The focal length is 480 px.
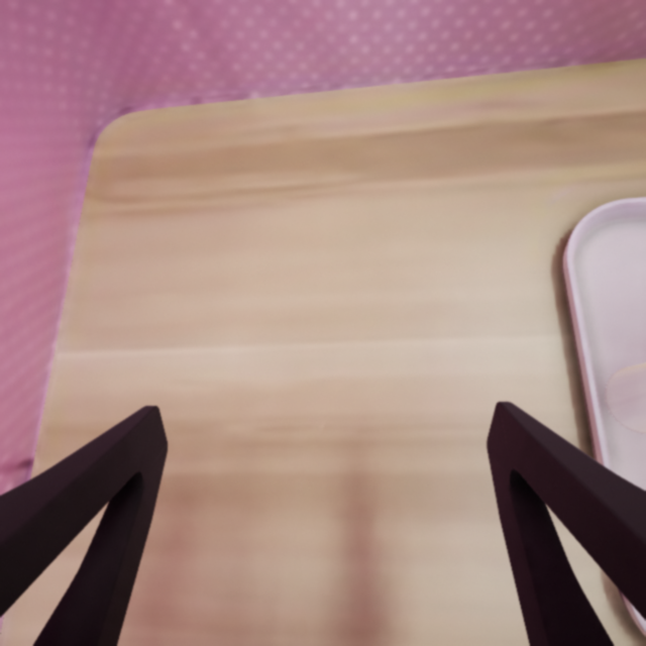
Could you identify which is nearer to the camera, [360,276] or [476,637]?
[476,637]

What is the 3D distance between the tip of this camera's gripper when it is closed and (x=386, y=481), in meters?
0.144

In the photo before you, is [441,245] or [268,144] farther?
[268,144]

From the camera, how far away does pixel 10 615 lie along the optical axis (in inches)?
9.68

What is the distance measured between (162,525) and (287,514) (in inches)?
2.63

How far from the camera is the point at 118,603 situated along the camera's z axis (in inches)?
3.67

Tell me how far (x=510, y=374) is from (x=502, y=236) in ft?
0.265

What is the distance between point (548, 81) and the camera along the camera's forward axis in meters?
0.303

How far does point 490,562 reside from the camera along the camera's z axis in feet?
0.731

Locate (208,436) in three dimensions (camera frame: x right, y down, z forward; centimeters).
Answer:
(-6.3, 6.2, 26.1)

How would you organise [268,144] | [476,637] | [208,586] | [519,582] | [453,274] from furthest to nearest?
[268,144], [453,274], [208,586], [476,637], [519,582]

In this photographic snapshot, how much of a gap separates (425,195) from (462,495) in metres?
0.171

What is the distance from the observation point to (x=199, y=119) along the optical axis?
1.097 ft

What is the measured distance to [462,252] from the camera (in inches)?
10.80

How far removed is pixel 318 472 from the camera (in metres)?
0.247

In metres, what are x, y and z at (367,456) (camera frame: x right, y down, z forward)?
(0.023, 0.069, 0.246)

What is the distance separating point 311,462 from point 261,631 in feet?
0.263

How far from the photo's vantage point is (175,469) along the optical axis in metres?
0.258

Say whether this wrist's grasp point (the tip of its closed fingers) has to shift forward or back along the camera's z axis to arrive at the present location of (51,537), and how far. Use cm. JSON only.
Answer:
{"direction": "back", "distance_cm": 4.1}

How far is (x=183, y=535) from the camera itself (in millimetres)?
246

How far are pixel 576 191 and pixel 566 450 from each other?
242mm

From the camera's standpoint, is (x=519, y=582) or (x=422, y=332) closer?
(x=519, y=582)

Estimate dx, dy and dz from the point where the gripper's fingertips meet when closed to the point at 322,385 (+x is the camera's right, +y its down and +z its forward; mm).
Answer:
(-1, 10, 149)

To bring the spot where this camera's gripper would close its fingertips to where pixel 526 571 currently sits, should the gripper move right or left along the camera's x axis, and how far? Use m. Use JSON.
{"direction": "right", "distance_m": 0.038}

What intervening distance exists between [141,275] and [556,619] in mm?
278

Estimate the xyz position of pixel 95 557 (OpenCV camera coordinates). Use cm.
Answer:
(-4.5, 4.6, 9.4)

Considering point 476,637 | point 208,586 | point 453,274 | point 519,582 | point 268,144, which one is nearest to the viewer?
point 519,582
